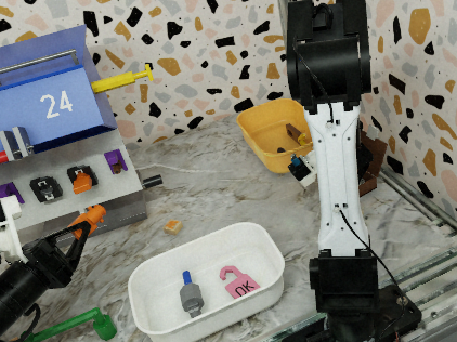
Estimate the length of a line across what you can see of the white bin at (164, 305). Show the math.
True size ≈ 24.9 cm
Edges: (133, 317), (280, 251)
Size in pixels = sqrt((280 - 133)^2 + (317 - 251)^2) = 161 px
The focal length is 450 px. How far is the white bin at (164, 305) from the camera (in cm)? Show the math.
Depth = focal length * true size / size in pixels = 450 * 24.9 / 161 = 69.6 cm
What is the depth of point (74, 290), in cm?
82.5
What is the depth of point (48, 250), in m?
0.588
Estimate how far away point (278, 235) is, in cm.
84.5
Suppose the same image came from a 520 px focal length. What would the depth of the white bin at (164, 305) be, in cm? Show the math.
Depth = focal length * true size / size in pixels = 520 * 24.9 / 161 = 80.4 cm
